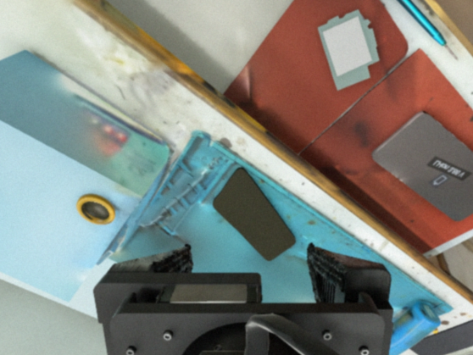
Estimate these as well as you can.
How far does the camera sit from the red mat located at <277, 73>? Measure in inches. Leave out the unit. 12.7
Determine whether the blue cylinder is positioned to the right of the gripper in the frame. yes
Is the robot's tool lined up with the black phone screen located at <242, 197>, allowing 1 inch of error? yes
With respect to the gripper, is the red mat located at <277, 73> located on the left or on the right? right
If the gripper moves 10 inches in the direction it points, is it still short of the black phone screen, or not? no
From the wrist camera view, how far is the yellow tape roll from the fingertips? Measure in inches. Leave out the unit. 6.2
